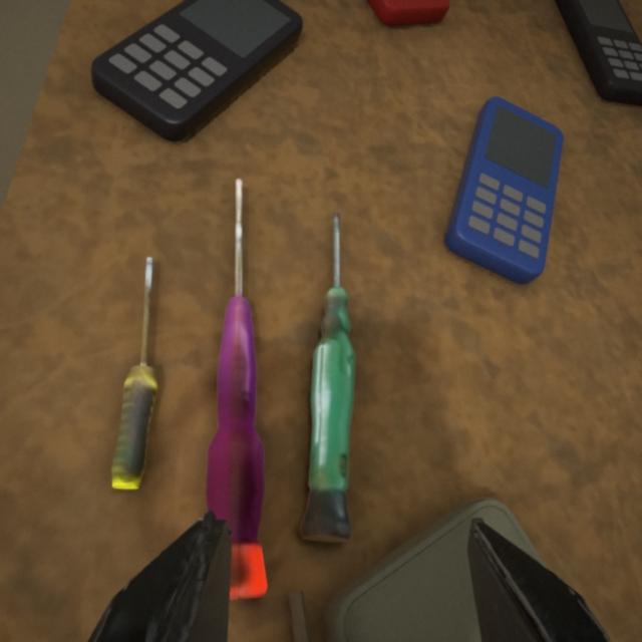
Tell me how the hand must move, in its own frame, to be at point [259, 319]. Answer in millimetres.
Left 29 mm / down 28 mm / forward 131 mm.
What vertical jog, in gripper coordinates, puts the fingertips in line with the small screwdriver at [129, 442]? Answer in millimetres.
Down 44 mm.
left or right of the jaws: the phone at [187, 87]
Left.
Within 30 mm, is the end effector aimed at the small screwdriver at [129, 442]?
No.
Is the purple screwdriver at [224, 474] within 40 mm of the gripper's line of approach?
No.
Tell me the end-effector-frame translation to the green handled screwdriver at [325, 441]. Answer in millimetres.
Left 2 mm / down 53 mm / forward 85 mm.
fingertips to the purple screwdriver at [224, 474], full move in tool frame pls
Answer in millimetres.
Left 35 mm / down 50 mm / forward 66 mm.
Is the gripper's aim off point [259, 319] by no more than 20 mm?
No.
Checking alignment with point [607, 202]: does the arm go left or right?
Right.
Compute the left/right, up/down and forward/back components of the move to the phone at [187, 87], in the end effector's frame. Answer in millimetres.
Left 64 mm / up 53 mm / forward 198 mm.
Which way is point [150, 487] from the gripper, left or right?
Left.
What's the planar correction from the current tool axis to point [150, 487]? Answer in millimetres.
Left 61 mm / down 61 mm.
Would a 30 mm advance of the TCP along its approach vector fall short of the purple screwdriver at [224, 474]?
Yes.
